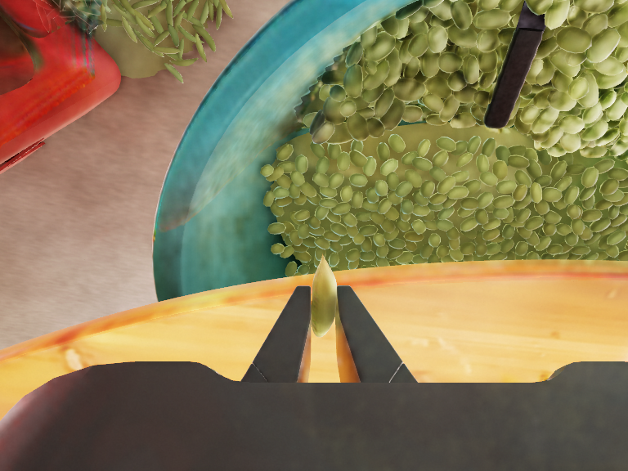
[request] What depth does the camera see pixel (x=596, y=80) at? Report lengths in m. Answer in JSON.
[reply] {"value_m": 0.26}
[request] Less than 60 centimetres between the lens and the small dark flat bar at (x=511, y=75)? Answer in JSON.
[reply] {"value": true}
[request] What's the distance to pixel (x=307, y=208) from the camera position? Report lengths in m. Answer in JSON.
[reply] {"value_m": 0.37}
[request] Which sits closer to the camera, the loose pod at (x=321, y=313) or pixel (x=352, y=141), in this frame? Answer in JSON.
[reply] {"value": "loose pod at (x=321, y=313)"}
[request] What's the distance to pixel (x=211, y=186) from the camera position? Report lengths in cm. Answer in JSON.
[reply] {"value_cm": 26}
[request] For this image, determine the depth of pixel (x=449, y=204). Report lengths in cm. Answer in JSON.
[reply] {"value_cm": 35}
